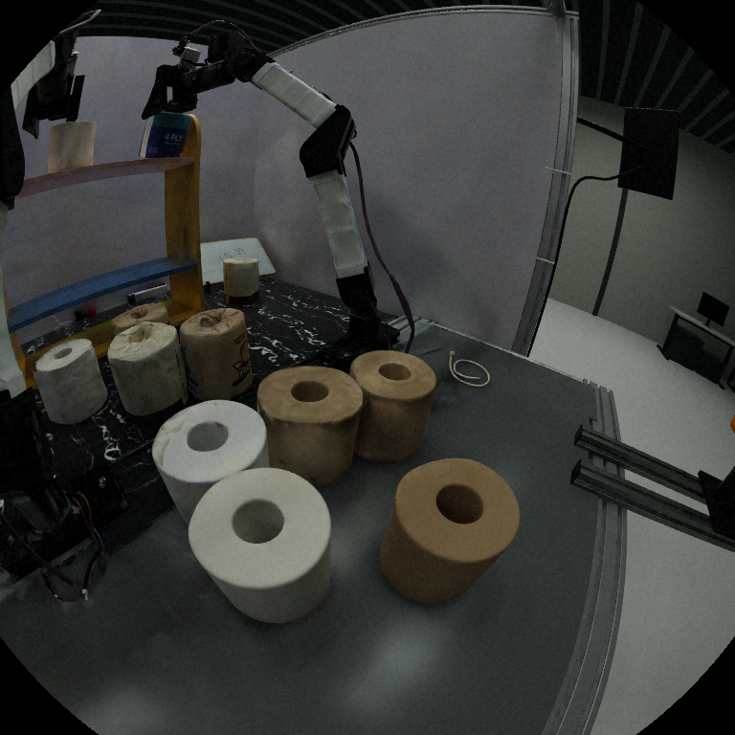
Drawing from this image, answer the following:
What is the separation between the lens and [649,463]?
359mm

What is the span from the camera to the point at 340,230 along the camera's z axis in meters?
0.512

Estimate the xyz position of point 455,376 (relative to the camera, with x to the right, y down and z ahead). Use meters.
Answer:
(0.169, 0.018, 0.588)

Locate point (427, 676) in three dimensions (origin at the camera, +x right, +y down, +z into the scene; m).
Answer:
(0.050, 0.255, 0.166)

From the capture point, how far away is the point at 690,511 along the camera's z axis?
0.260 m

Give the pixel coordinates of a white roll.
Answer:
[272, 521]

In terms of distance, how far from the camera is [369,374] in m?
0.376

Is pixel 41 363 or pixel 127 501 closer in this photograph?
pixel 127 501

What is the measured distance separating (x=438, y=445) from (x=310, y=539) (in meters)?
0.277

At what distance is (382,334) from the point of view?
66.1 cm

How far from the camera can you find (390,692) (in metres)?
0.153

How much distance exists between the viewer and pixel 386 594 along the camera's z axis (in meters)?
0.237

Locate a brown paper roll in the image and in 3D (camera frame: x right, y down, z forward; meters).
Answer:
(212, 349), at (-0.218, -0.025, 0.405)

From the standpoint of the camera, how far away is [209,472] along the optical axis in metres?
0.222

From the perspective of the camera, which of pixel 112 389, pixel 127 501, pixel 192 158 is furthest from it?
pixel 192 158

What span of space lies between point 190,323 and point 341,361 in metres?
0.268

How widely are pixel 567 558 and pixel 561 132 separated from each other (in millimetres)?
809

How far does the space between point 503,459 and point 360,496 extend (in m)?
0.214

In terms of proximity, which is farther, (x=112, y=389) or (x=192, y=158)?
(x=192, y=158)
